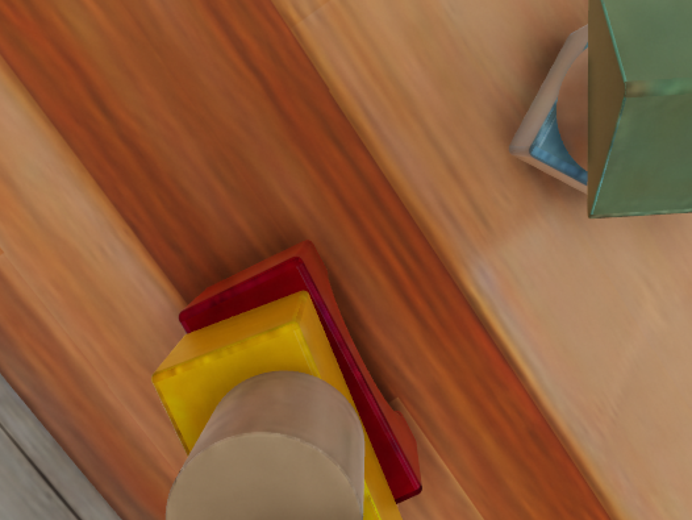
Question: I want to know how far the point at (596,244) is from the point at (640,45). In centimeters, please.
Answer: 8.6 cm

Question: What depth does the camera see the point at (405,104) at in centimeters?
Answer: 18.5 cm

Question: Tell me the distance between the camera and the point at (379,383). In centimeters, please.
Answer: 19.6 cm

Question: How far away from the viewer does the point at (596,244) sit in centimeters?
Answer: 18.9 cm

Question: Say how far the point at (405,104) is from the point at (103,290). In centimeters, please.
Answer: 8.7 cm

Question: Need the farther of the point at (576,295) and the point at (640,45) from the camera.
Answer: the point at (576,295)

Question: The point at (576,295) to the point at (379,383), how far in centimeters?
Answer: 5.4 cm

